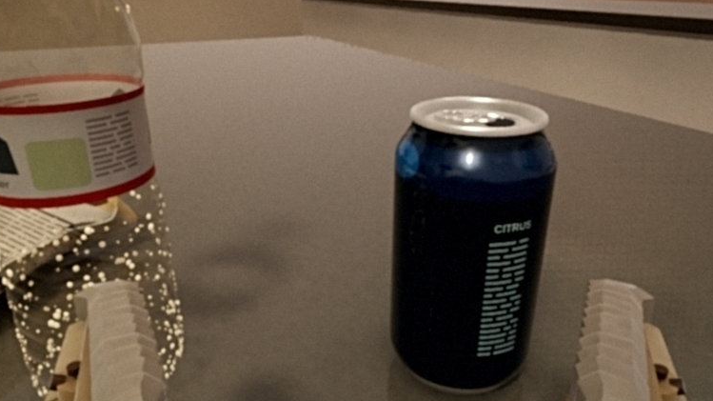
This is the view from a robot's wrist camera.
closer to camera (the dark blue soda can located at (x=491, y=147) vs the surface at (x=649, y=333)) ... The surface at (x=649, y=333)
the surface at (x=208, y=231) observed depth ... 40.0 centimetres
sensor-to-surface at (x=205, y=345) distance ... 27.7 centimetres
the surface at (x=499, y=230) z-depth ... 20.6 centimetres
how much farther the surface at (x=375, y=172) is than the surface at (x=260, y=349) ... 24.6 centimetres
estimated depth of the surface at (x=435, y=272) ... 21.8 centimetres
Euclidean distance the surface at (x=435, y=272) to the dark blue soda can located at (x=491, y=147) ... 5.5 centimetres
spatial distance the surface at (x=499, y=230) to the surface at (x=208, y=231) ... 25.3 centimetres
